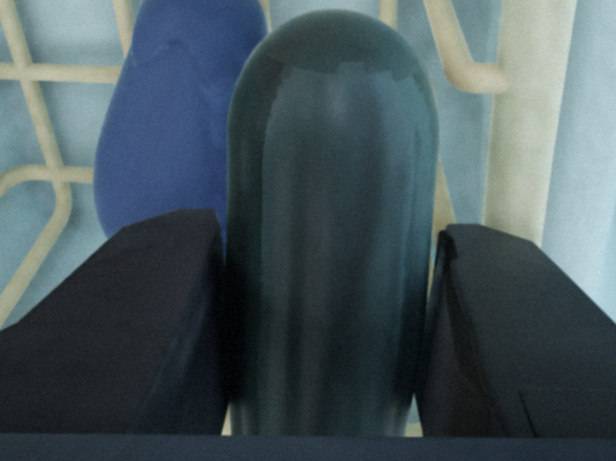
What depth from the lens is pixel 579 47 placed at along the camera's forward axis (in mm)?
85

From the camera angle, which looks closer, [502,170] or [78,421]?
[78,421]

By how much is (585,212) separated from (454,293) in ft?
0.108

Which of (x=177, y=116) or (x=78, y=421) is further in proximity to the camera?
(x=177, y=116)

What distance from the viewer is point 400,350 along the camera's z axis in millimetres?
85

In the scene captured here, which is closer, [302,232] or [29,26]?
[302,232]

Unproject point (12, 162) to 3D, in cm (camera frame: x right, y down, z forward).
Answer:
(-6.8, -1.6, 17.7)

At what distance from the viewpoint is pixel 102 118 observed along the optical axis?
0.557ft

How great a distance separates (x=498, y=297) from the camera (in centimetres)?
7.4

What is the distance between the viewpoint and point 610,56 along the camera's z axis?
0.279ft

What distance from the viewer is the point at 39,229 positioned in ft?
0.601

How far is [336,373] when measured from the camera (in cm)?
8.2

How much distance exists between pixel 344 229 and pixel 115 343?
23 millimetres

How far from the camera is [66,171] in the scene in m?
0.172

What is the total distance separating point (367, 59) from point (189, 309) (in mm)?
29

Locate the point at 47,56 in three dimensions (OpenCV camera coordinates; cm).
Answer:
(-5.5, -3.7, 16.2)

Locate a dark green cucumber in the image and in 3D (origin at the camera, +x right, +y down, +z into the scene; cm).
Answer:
[312, 83], at (0.0, -1.3, 6.8)
